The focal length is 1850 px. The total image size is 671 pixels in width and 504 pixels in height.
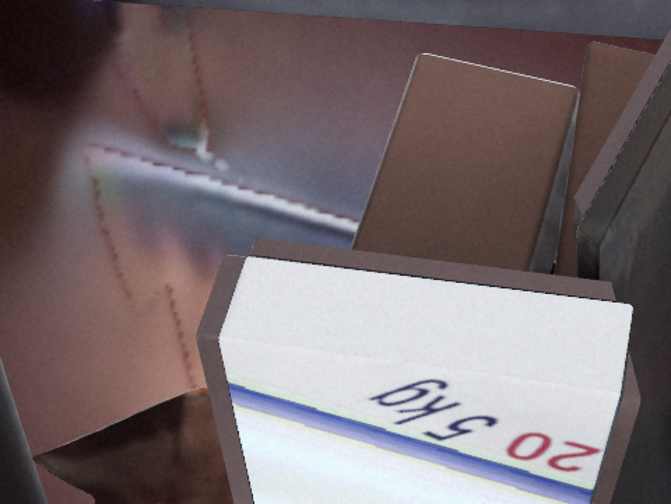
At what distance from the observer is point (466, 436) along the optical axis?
799 millimetres

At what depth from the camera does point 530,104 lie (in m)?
0.919

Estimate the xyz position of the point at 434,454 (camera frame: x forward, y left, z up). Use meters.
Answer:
(0.817, -0.044, -0.089)

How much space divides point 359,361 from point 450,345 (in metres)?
0.039

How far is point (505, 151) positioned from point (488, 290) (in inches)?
5.04

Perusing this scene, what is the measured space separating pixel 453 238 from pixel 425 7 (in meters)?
1.321

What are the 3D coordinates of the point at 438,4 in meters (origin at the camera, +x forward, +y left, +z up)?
(2.161, -0.120, 0.288)

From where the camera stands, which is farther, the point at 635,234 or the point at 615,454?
the point at 635,234

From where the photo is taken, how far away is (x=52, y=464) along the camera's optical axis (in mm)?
990

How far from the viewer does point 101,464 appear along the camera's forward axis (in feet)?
3.235

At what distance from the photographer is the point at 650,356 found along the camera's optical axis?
862mm

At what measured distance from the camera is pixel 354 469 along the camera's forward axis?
2.781ft

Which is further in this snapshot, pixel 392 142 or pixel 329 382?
pixel 392 142

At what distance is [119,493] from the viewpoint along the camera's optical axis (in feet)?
3.198

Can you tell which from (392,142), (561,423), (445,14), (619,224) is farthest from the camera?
(445,14)

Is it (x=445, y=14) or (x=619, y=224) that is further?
(x=445, y=14)

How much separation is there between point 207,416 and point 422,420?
0.227 metres

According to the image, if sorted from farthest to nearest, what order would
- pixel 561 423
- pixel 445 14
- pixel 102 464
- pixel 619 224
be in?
1. pixel 445 14
2. pixel 102 464
3. pixel 619 224
4. pixel 561 423

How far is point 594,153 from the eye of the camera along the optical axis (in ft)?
3.552

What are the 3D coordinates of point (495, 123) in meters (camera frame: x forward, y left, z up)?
(0.913, -0.079, 0.063)

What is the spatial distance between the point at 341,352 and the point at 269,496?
13.4cm

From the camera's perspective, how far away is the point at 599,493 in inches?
31.57

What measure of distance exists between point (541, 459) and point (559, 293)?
7.2 cm
